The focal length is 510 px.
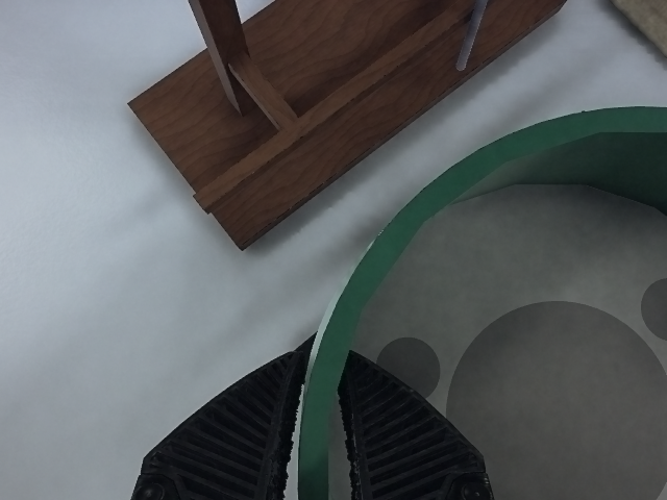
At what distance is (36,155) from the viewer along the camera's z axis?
0.254 m

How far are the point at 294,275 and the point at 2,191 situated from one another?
0.150 meters

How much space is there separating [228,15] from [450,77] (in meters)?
0.122

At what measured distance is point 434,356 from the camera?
6.77 inches

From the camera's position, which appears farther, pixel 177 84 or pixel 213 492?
pixel 177 84

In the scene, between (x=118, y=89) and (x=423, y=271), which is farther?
(x=118, y=89)

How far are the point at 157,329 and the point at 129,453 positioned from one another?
2.25 inches

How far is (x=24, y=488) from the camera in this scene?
230 mm

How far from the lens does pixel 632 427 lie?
17.2cm

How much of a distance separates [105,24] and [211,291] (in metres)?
0.151

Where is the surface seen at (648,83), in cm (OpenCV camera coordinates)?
(16.5, -8.7, 26.7)

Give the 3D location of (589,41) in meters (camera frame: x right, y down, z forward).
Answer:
(0.136, -0.111, 0.270)

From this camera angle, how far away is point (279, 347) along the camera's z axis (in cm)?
24.2

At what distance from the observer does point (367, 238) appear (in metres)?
0.251

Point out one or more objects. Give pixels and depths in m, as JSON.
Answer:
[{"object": "long thin utensil", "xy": [478, 10], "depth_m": 0.198}]

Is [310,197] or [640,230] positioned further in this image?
[310,197]

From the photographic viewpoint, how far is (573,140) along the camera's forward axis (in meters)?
0.126

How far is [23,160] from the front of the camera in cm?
25.3
